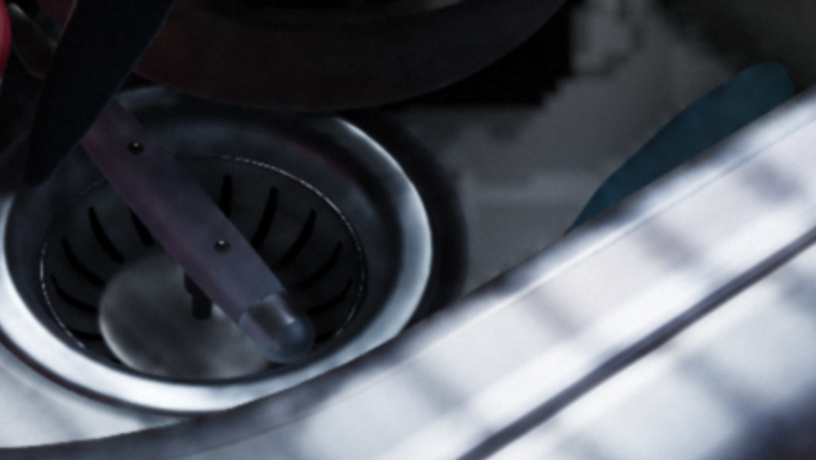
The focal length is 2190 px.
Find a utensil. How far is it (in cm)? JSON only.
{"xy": [117, 134], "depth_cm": 53.0}
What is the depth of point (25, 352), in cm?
49.2
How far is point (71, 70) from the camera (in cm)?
41.2
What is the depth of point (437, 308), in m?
0.509
